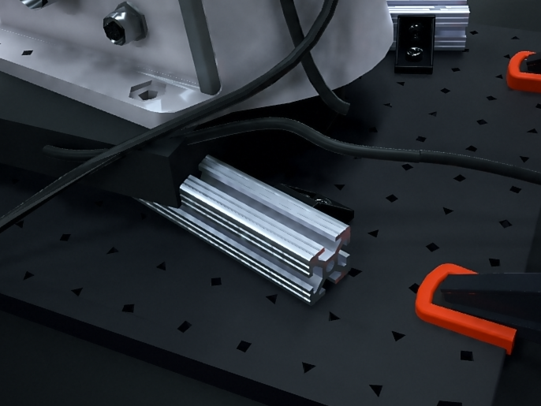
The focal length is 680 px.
**Which lies at a shorter distance from the camera: pixel (57, 328) or pixel (503, 1)?**
Closer: pixel (57, 328)

**If I'm looking through this camera, how far away is pixel (81, 147)?**
Estimated at 0.291 m.

**Pixel (114, 46) and pixel (220, 298): which of them is farther from the lens?**
Pixel (114, 46) is the farther one.

